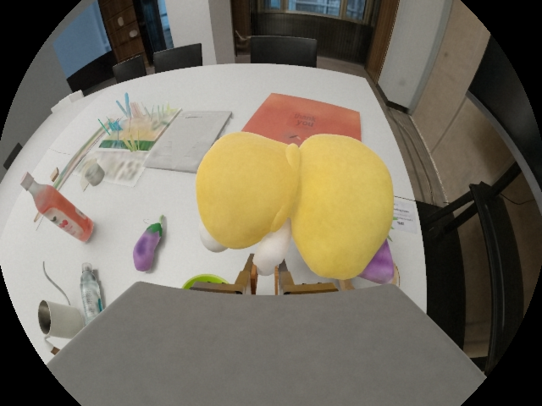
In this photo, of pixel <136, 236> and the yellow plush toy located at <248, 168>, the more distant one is pixel <136, 236>.
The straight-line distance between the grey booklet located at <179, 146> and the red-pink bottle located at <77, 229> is 32.8 centimeters.
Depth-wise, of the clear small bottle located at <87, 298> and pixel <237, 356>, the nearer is pixel <237, 356>.
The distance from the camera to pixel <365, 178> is 13.3 centimeters.
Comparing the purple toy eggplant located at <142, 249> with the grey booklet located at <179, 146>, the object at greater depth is the grey booklet.
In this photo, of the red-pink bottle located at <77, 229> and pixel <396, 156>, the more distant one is pixel <396, 156>.
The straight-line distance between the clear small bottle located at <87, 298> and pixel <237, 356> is 38.8 centimeters.
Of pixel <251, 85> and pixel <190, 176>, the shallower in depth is pixel <190, 176>.
